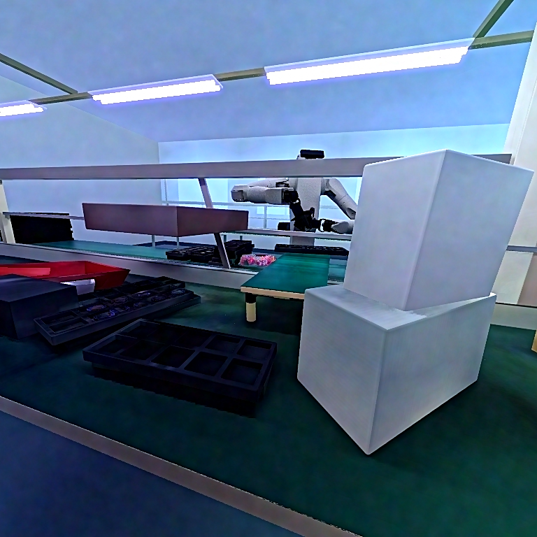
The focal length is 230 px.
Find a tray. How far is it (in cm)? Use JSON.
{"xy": [196, 349], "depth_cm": 47.3}
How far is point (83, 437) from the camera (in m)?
0.354
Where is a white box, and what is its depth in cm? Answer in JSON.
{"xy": [356, 334], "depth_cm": 33.2}
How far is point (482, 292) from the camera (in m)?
0.426
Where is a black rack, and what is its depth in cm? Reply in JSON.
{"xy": [282, 249], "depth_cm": 122.8}
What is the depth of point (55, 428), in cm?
37.2
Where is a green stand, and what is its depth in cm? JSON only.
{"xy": [283, 282], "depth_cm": 68.2}
